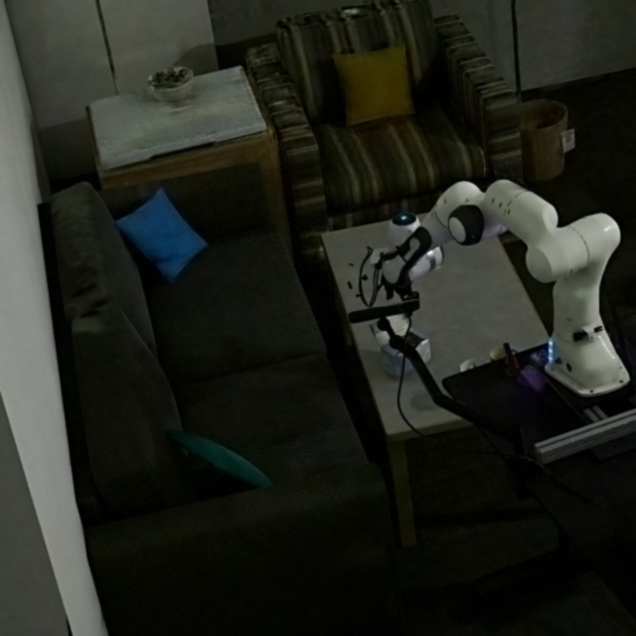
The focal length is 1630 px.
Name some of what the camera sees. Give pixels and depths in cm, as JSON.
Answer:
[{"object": "teal cushion", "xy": [219, 455], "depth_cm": 424.3}, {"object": "yellow cushion", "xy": [371, 81], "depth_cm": 599.1}]

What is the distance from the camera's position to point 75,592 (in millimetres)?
3452

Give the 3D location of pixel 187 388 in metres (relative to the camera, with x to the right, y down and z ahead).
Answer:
(-0.390, 0.209, 4.858)

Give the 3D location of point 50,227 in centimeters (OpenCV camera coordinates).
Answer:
(-85.7, -29.1, 520.9)

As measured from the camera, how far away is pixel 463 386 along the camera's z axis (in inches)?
164.16

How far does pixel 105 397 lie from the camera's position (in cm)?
431.9

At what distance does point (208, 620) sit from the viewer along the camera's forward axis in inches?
165.60

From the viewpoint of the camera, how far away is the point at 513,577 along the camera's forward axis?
4.529 metres

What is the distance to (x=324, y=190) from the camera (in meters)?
5.768

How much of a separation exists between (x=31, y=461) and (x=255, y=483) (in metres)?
1.222

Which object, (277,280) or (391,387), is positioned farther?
(277,280)

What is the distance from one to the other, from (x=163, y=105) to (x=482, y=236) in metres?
2.044

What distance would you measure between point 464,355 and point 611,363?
872 mm

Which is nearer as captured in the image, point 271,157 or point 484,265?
point 484,265

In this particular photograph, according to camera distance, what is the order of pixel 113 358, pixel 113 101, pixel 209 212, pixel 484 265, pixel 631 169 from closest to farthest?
pixel 113 358, pixel 484 265, pixel 209 212, pixel 113 101, pixel 631 169

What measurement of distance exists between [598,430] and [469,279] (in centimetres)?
131.6

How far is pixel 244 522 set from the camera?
160.04 inches

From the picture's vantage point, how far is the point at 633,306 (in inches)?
222.20
